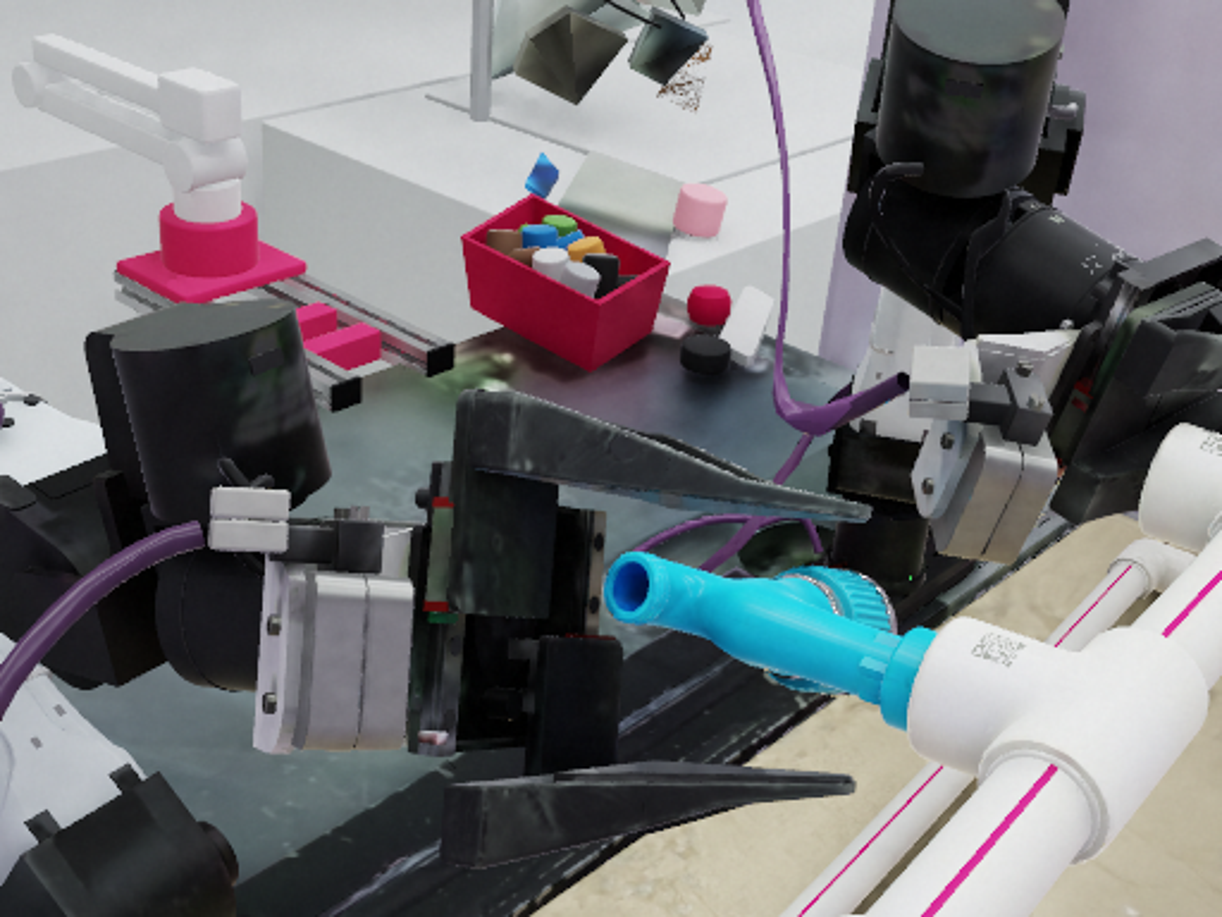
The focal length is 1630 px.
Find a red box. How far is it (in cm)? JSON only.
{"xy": [628, 311], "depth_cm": 144.2}
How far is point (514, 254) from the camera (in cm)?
150.1
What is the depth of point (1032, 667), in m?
0.394
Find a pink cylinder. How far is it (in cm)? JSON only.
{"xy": [705, 208], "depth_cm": 176.3}
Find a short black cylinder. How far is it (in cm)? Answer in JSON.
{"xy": [702, 354], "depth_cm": 142.9}
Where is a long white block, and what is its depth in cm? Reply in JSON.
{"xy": [745, 337], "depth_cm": 148.5}
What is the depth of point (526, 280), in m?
1.447
